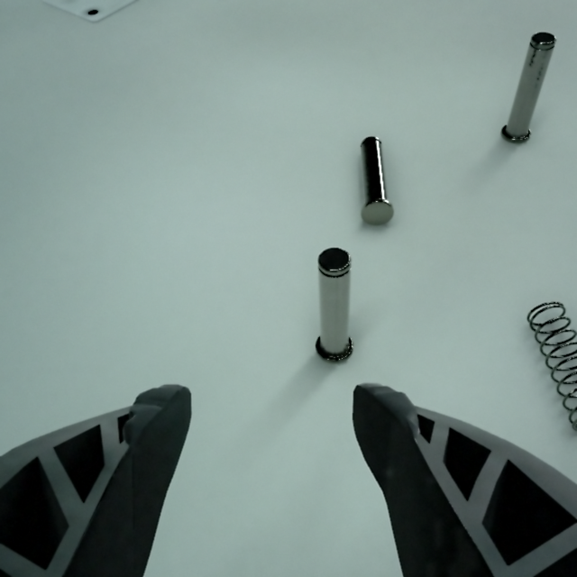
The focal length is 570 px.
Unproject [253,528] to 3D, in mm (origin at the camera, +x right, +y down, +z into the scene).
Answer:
(-12, 85, 203)

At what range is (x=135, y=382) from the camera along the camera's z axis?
24.3cm

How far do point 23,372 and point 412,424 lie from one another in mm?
208

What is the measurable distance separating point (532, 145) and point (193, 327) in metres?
0.215

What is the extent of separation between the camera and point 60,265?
28.8 centimetres

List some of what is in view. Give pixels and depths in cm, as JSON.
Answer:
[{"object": "metal spring", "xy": [566, 344], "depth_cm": 22.4}, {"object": "silver metal pin", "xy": [326, 343], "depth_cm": 23.6}]

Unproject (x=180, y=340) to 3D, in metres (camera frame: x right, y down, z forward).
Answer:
(-0.048, 0.023, 0.256)

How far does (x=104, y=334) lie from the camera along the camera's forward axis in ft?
0.853

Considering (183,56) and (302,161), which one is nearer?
(302,161)

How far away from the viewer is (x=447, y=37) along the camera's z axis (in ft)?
1.317

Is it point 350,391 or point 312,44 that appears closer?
point 350,391

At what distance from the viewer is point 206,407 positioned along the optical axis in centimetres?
23.4

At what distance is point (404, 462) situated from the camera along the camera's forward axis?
0.091 meters

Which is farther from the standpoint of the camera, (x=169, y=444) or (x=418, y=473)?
(x=169, y=444)

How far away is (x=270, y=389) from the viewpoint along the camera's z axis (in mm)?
237

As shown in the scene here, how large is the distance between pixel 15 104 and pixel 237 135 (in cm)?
15.8

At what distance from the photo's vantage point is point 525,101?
1.005 feet

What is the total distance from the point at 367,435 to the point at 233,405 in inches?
4.99
